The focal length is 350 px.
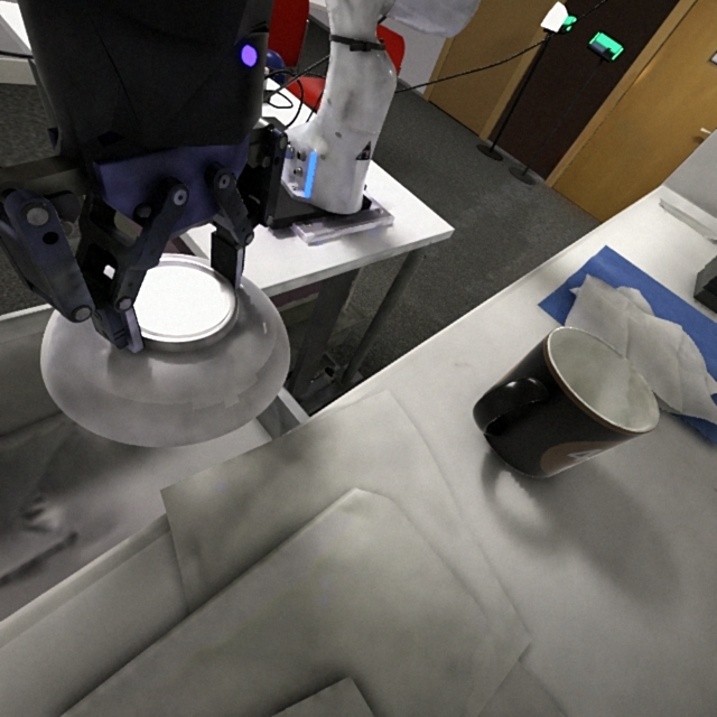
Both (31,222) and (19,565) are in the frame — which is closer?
(31,222)

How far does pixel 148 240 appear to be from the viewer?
0.498ft

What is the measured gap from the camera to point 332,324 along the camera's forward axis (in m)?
0.92

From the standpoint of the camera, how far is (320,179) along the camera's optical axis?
0.64 meters

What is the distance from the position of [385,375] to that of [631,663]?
0.818 feet

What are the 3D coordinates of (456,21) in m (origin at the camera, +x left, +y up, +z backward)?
(-0.139, 0.477, -0.501)

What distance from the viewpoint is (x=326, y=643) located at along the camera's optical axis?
17.8 centimetres

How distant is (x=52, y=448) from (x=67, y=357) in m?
0.24

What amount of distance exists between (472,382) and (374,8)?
51.7cm

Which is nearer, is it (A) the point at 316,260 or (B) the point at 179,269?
(B) the point at 179,269

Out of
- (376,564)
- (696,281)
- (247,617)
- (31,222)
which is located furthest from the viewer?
(696,281)

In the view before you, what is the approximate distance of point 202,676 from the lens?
6.09 inches

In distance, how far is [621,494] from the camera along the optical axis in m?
0.31

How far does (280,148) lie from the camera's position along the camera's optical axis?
0.643ft

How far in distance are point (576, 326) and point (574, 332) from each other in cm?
19.2

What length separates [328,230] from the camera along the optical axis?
2.162ft

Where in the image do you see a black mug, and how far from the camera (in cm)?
[529, 433], 26.1 cm

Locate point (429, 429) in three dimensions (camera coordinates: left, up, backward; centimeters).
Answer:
(-5.8, -5.8, -28.7)
